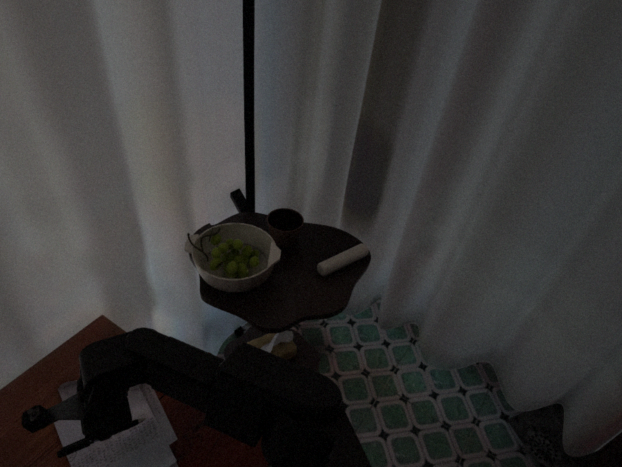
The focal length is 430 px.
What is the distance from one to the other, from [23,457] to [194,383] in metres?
0.404

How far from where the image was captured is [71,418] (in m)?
0.620

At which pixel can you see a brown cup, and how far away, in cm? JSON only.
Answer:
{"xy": [285, 229], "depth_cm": 94.8}

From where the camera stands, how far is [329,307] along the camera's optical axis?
0.866 metres

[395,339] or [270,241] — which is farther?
[395,339]

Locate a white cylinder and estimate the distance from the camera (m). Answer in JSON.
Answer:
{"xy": [357, 250], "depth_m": 0.967}

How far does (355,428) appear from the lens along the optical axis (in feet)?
4.355

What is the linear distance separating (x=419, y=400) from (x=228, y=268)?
92.7cm

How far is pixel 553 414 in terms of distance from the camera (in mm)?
1435

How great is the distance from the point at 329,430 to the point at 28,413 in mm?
435

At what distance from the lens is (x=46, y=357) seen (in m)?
0.865

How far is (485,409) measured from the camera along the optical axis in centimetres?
142.3

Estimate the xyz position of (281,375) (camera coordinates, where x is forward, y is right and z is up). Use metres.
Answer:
(0.574, -0.039, -0.193)

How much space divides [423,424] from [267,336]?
1.911ft

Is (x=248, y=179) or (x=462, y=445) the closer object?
(x=248, y=179)

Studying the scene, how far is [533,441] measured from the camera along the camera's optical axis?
135.5cm

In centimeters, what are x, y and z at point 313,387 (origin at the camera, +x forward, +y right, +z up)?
(56.7, 0.3, -20.6)

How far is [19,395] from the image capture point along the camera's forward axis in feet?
2.624

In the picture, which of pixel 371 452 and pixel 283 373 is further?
pixel 371 452
